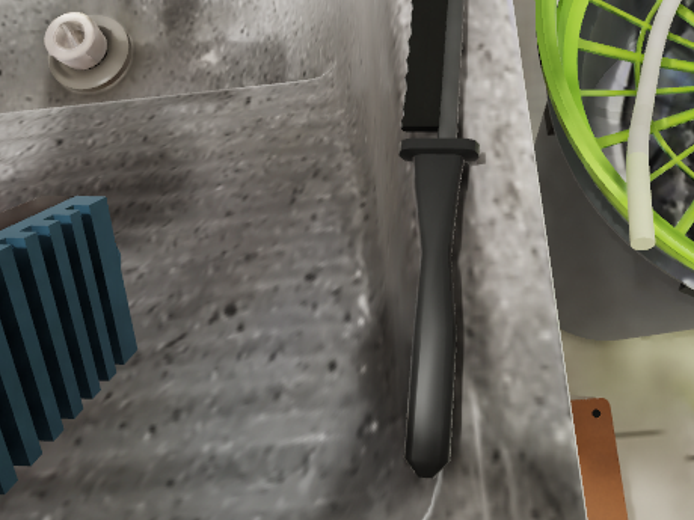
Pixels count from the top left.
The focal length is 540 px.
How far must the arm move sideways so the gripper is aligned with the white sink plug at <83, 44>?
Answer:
22.6 centimeters left
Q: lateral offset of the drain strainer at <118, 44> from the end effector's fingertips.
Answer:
21.4 centimeters left
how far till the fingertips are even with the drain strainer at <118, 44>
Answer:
33.0 centimeters
